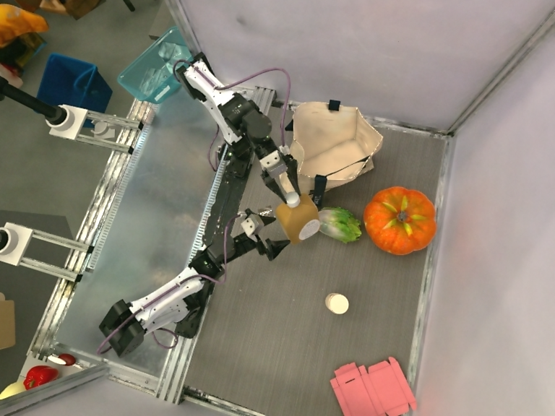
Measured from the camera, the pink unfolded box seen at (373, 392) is 103cm away.
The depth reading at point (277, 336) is 110cm.
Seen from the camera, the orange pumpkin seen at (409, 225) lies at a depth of 102cm.
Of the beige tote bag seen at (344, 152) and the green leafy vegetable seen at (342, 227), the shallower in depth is the green leafy vegetable.
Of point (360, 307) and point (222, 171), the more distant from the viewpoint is point (222, 171).
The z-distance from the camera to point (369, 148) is 114cm.
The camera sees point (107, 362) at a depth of 113cm.
